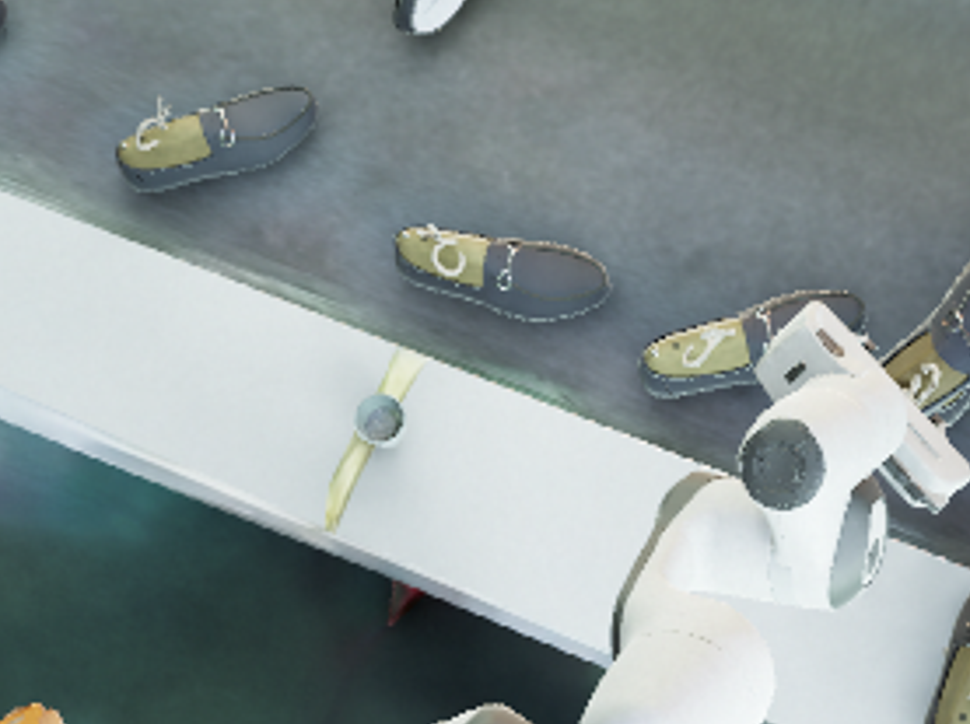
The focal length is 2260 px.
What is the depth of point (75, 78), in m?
2.667
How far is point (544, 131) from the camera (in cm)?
249.4
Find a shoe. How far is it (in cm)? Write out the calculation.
Position in the image: (183, 141)
Endpoints: (115, 155), (318, 107)
Span in pixels = sqrt((318 - 115)^2 + (155 - 107)^2) = 209 px
Actual span: about 23.4 cm
Distance = focal length * actual span / span in pixels = 2260 * 23.4 / 209 = 253.0 cm
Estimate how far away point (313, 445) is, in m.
2.447
